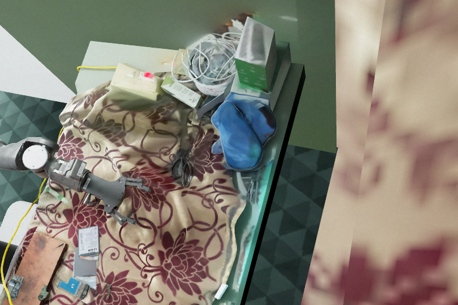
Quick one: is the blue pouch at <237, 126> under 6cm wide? Nope.
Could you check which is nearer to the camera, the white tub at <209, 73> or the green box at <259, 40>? The green box.
